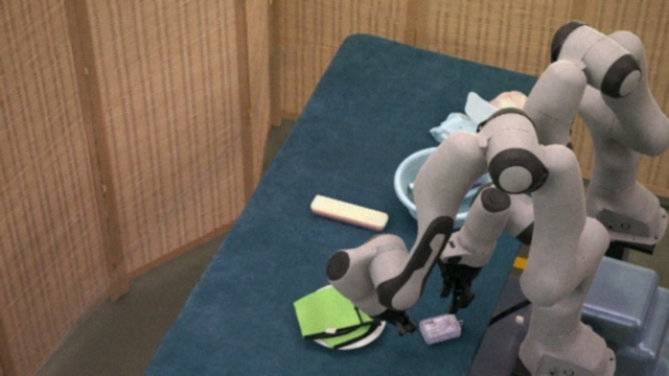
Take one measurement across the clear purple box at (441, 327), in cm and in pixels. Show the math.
Actual size ≈ 9.1 cm
Edges: (421, 333), (458, 323)
Size in the image = √((458 - 421)² + (333 - 323)²) = 38 px
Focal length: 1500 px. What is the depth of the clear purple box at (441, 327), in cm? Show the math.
Depth = focal length · actual size / size in the image = 1500 · 9.1 / 38 = 359.2 cm
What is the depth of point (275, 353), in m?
3.528
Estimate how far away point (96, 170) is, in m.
4.273
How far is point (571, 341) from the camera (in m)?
3.397
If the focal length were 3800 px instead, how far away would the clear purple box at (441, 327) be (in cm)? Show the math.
Depth = focal length · actual size / size in the image = 3800 · 9.1 / 38 = 910.0 cm
